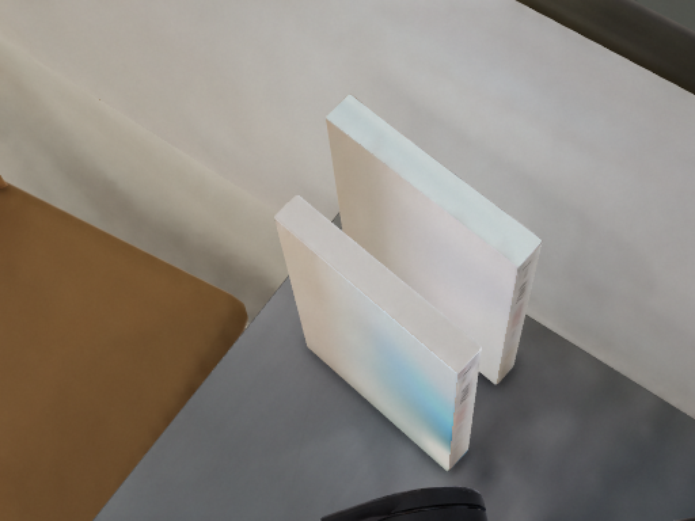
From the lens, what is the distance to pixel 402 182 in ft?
2.402

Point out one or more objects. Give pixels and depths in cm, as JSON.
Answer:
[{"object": "white book", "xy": [388, 316], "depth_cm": 69.1}]

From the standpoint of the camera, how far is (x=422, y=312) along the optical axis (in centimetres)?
69.0

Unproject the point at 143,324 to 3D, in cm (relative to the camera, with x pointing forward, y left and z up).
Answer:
(124.0, 21.5, -6.8)

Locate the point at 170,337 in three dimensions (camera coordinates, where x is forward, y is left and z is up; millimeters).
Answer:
(1233, 185, -80)

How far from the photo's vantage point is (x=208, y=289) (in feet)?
4.125

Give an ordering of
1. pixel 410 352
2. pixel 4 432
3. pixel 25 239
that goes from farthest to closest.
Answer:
pixel 25 239, pixel 4 432, pixel 410 352

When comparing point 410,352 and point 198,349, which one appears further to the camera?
point 198,349

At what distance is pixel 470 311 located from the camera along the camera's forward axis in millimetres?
822

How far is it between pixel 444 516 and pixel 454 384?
7.9 centimetres

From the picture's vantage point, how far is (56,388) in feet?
3.997

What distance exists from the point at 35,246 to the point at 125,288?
11.5cm

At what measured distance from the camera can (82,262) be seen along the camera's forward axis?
1274 millimetres

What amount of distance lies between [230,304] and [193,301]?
39 millimetres

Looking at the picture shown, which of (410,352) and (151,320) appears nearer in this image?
(410,352)

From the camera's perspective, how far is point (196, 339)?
4.035ft

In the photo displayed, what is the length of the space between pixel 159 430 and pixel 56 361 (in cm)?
13.5

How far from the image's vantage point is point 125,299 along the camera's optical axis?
125.3 centimetres
